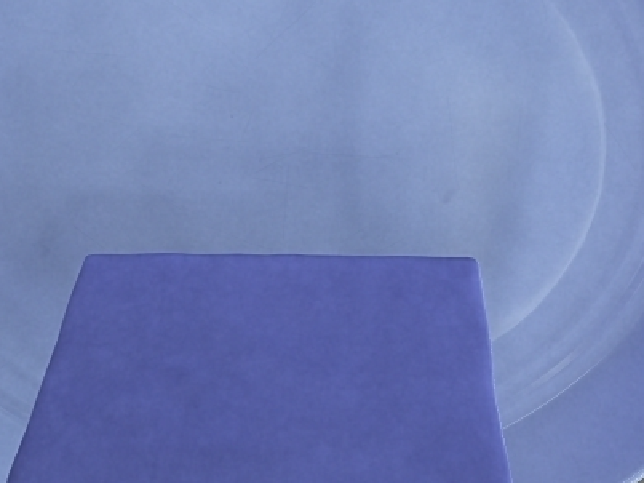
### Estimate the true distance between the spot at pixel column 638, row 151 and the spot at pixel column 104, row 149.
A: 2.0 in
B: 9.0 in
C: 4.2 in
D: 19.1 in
C

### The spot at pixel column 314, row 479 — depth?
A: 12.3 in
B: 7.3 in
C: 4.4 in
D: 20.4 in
C

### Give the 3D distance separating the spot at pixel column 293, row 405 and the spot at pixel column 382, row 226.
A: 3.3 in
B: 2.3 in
A

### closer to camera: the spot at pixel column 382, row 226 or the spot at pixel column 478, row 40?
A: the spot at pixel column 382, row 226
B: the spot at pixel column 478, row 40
B

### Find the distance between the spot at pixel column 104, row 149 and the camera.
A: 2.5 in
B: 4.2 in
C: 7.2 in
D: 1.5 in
C

